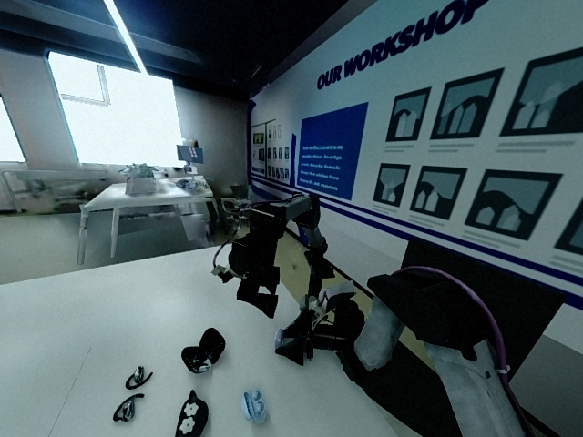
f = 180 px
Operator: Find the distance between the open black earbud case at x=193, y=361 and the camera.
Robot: Approx. 418 millimetres.
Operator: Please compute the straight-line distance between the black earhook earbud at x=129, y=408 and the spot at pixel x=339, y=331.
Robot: Approx. 465 millimetres.
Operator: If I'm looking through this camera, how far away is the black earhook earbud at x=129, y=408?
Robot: Approx. 357 millimetres.
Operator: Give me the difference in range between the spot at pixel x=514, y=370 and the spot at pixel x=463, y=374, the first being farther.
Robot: Approx. 374 millimetres.
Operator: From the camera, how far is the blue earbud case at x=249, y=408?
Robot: Approx. 356 millimetres.
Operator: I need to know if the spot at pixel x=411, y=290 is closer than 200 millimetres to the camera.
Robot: No.
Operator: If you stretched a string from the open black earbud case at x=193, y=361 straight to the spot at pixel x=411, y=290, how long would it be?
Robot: Approx. 490 millimetres.
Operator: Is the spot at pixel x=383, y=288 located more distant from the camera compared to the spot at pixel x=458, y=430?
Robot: No.
